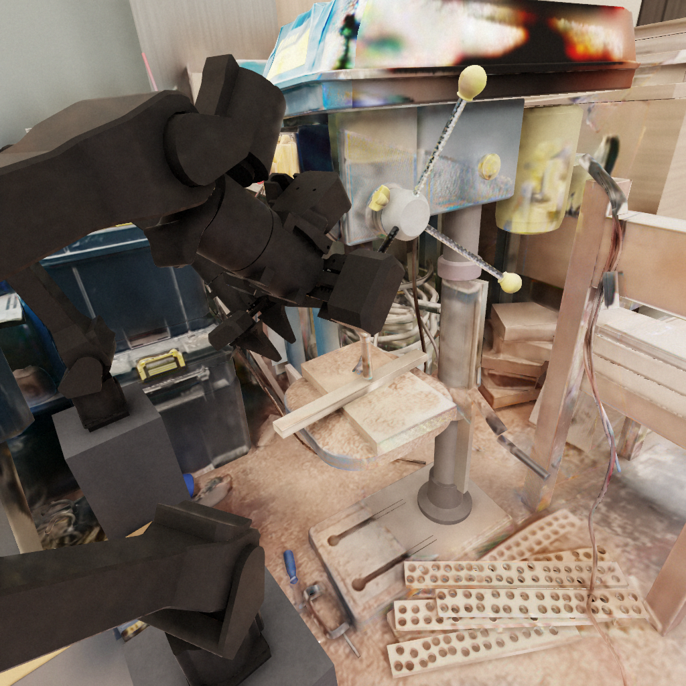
straight-line distance the spot at (417, 49) to the plank seen at (673, 377) (inches) = 24.5
farther one between the light wooden strip seen at (399, 367) and the feed handle seen at (411, 216) = light wooden strip
the wooden board seen at (402, 422) depth from viewpoint (inches) = 24.6
real distance the spot at (517, 205) to the wooden board seen at (402, 422) (inches) = 15.2
the perforated strip seen at (612, 603) to the spot at (371, 465) dist (inches) = 21.2
